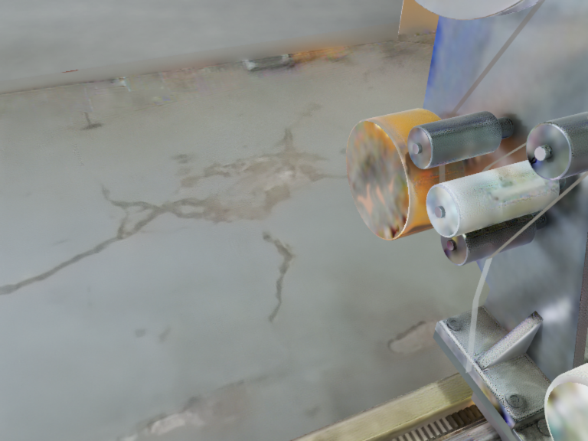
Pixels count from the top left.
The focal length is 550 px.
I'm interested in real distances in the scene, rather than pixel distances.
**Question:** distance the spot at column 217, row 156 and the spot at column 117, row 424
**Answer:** 1.04 m

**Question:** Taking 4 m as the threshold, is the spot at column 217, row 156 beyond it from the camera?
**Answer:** no

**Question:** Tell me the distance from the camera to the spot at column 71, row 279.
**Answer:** 1.53 m

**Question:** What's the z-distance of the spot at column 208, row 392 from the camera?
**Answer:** 1.29 m

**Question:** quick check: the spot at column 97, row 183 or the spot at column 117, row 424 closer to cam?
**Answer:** the spot at column 117, row 424

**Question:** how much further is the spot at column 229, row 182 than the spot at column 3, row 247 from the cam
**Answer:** 0.27 m

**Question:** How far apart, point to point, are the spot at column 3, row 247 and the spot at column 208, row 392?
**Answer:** 0.80 m

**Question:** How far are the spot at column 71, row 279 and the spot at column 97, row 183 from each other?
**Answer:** 0.43 m

